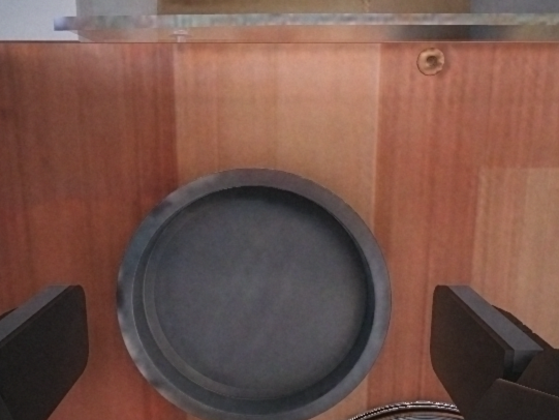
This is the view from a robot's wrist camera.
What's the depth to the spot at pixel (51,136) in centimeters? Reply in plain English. The spot at pixel (51,136) has a depth from the camera of 14.2cm.
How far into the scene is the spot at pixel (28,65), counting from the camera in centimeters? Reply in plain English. The spot at pixel (28,65) sits 13.8cm from the camera.
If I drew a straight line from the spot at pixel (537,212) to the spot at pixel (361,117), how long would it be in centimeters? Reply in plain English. As the crow flies, the spot at pixel (537,212) to the spot at pixel (361,117) is 6.0cm.
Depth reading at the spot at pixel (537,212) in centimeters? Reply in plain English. Measured from the camera, the spot at pixel (537,212) is 14.7cm away.
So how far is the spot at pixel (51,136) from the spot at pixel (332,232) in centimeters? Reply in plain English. The actual distance between the spot at pixel (51,136) and the spot at pixel (332,232) is close to 8.6cm.
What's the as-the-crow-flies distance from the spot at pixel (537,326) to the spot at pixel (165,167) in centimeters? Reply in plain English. Straight-line distance, the spot at pixel (537,326) to the spot at pixel (165,167): 12.4cm.
